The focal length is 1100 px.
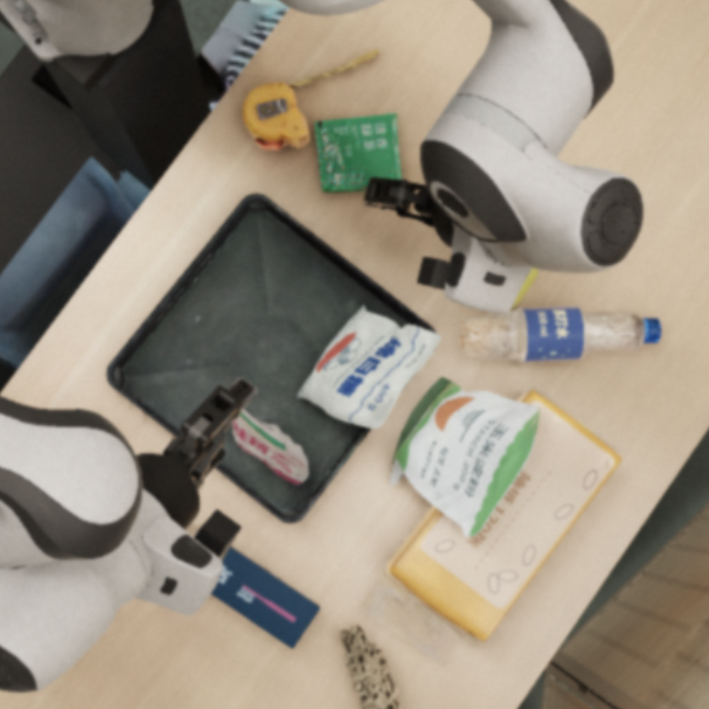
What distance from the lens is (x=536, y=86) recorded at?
0.848m

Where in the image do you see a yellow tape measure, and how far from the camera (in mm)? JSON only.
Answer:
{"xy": [274, 127], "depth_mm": 1279}

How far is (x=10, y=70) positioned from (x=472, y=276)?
1.314 metres

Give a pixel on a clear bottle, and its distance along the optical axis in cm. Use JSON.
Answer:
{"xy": [576, 338], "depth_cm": 123.8}

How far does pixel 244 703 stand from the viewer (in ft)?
4.055

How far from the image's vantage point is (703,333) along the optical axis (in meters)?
1.304

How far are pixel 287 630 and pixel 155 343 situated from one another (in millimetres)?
360

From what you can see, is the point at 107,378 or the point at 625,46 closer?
the point at 107,378

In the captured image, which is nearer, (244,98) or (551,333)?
(551,333)

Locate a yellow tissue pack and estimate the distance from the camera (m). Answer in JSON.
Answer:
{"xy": [553, 505], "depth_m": 1.196}

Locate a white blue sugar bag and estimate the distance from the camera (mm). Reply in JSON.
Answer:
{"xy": [360, 360], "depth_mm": 1183}

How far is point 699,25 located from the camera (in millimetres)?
1349

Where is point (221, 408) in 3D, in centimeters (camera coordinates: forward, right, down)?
(94.8, -11.4, 4.6)

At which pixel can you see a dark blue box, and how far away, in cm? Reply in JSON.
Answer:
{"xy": [287, 624], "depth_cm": 121.1}

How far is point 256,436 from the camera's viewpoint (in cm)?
117.2

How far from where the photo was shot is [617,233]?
0.863 m

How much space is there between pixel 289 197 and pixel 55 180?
2.669ft

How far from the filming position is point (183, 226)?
4.264ft

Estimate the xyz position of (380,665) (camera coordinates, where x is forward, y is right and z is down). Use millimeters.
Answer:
(1215, 28, 346)

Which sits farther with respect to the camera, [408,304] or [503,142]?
[408,304]

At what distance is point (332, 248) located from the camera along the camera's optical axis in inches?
49.86

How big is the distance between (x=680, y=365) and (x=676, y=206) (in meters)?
0.189
